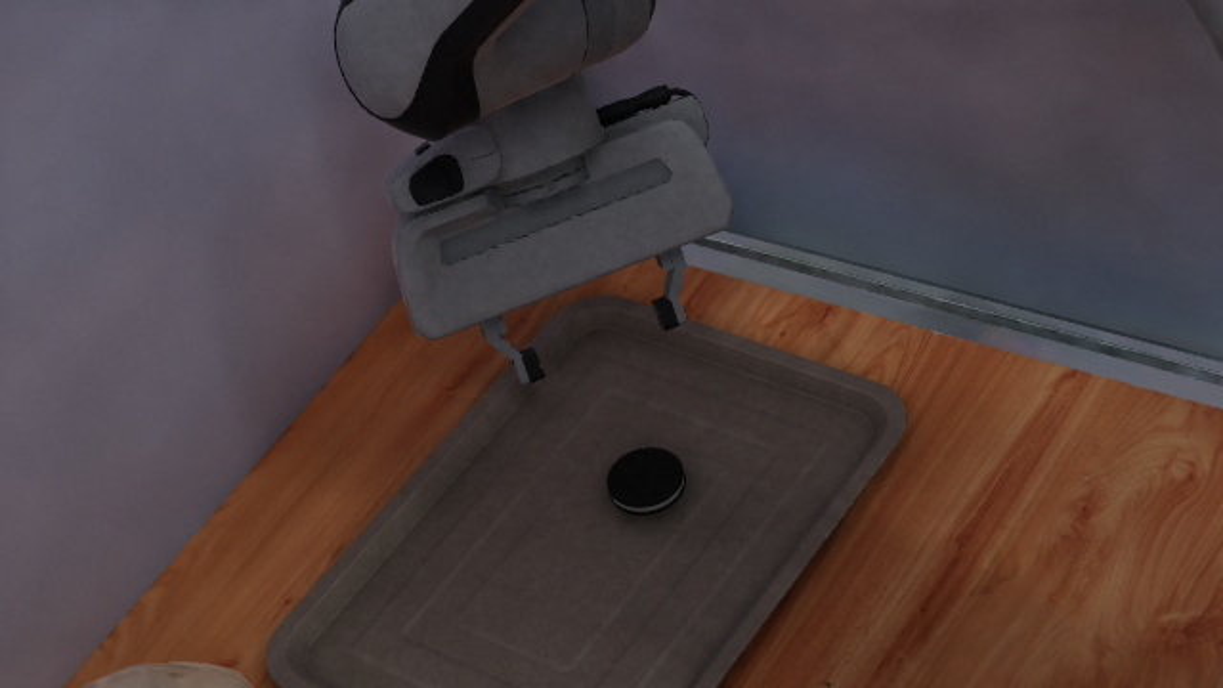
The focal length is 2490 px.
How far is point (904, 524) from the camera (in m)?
1.443
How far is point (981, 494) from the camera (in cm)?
144.9
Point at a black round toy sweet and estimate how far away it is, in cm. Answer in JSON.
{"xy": [650, 486], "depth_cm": 148.6}
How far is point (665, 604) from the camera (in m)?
1.432
